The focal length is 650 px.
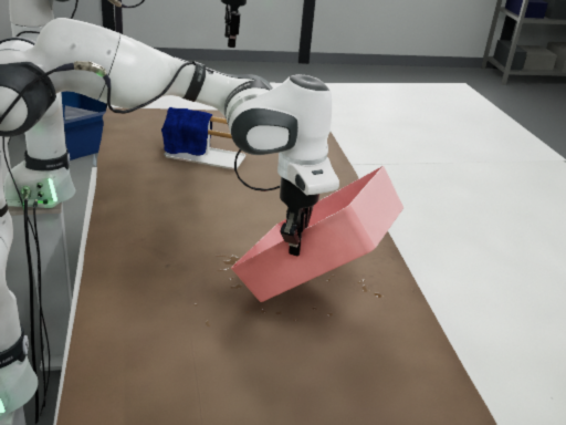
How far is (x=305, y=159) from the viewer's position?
112.2 centimetres

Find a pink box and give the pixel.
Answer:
[358,214]

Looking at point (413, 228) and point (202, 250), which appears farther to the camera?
point (413, 228)

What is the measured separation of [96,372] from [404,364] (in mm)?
612

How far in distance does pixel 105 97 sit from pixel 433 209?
115.6 cm

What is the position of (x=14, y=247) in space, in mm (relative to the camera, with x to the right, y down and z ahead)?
(-1175, 153, 2827)

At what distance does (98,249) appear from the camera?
1.58 m

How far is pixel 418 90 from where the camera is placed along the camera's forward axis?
2.86 metres

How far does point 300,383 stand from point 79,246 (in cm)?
188.1

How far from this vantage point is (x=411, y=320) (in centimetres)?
144.8

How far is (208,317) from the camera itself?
140.0cm

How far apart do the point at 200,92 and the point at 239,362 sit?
536 millimetres

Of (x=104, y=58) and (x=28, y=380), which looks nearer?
(x=104, y=58)

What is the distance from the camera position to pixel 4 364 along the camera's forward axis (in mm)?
1218

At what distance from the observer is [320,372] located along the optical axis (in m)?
1.28

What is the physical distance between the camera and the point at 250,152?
1.09 meters

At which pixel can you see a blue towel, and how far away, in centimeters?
(185,126), 197.8 centimeters

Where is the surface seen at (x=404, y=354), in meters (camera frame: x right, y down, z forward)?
(0.253, 0.297, 1.349)

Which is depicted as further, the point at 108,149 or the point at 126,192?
the point at 108,149
